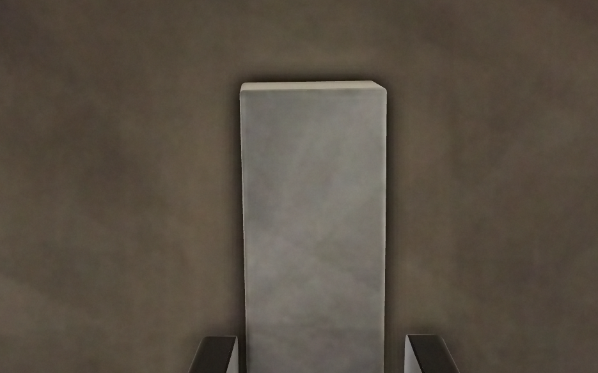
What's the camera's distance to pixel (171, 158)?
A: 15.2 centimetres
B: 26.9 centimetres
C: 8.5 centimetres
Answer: A: 15.2 centimetres
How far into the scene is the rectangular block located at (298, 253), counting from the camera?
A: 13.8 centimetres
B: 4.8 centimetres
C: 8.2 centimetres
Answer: A: 13.8 centimetres
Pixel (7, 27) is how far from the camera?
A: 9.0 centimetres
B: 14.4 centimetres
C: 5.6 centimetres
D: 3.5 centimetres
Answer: B: 14.4 centimetres
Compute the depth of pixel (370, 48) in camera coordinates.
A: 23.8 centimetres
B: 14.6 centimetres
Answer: B: 14.6 centimetres
